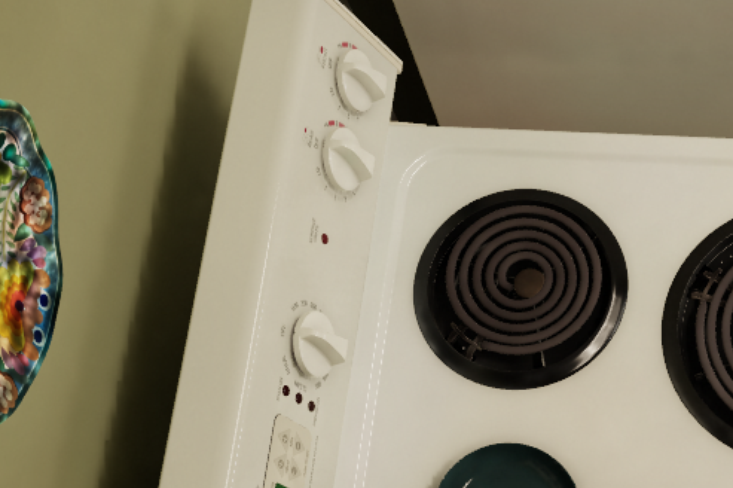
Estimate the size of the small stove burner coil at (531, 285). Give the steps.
True span: about 13.9 cm
Edge pixels: (446, 277), (599, 292)
Span in the image = sqrt((599 - 446)^2 + (292 - 277)^2) = 154 px
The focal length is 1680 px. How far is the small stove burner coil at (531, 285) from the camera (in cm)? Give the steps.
Distance from the camera = focal length * true span / span in the image = 1680 * 13.9 / 154 = 151.6 cm
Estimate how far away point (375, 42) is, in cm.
144.3
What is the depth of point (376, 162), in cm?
143.4
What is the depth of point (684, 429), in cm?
145.1
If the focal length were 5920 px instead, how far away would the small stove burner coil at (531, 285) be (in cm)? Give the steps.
Distance from the camera = focal length * true span / span in the image = 5920 * 13.9 / 154 = 534.3 cm
